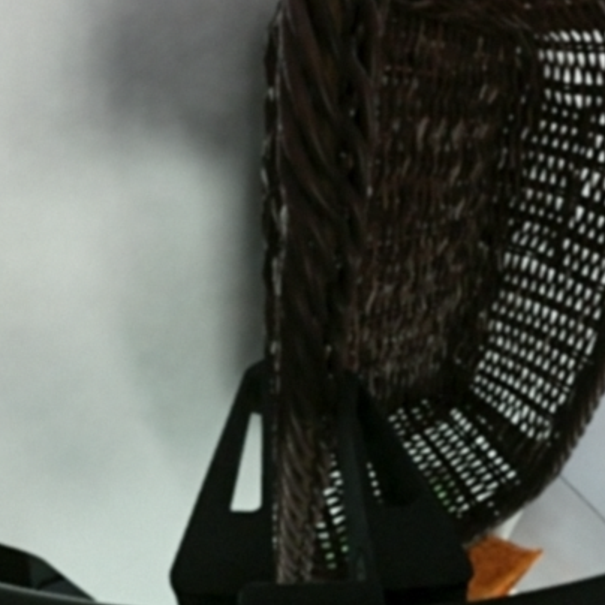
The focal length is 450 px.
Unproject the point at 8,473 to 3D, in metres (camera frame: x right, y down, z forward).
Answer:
(-0.147, 0.081, 0.178)

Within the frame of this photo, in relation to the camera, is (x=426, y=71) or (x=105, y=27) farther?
(x=426, y=71)

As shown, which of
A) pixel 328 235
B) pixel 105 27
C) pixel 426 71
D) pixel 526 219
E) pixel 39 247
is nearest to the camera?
pixel 328 235

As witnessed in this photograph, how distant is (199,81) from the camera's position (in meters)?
0.15

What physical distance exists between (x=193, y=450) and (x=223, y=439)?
15.8 cm

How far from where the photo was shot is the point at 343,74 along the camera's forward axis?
73 millimetres

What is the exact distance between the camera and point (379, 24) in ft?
0.23

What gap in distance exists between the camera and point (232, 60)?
0.15 meters

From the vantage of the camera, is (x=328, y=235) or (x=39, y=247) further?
(x=39, y=247)

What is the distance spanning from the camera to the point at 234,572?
59 millimetres

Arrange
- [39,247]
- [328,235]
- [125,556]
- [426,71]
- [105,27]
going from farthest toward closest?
1. [125,556]
2. [426,71]
3. [39,247]
4. [105,27]
5. [328,235]

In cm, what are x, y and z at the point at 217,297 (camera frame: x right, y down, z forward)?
(-3.8, -0.3, 19.9)

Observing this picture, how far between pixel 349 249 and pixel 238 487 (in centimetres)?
22.5

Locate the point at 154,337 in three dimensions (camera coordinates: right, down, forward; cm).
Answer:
(-6.5, 1.5, 19.2)

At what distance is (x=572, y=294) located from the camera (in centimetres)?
21.1

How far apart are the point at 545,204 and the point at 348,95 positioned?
18.0 cm

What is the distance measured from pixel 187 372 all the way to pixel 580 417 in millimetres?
214

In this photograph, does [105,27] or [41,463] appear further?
[41,463]

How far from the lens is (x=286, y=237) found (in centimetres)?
8.5

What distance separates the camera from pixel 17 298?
5.98 inches

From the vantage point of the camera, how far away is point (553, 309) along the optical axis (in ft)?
0.73

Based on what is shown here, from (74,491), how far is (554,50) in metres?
0.33

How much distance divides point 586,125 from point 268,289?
0.17 metres
